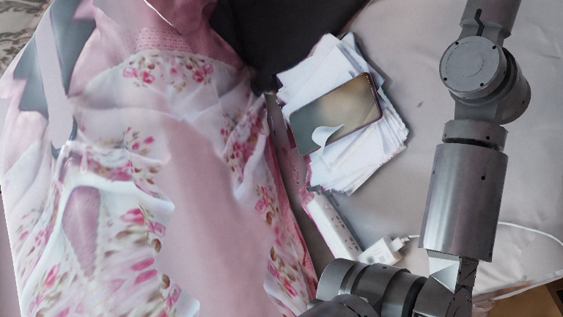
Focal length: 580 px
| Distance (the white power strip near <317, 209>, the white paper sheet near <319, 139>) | 0.12 m |
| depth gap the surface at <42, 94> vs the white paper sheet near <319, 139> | 0.16 m |
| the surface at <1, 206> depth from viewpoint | 2.03 m |
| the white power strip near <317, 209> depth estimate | 0.95 m |
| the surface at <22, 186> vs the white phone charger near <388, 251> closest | the white phone charger near <388, 251> |
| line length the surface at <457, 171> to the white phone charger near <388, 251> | 0.33 m |
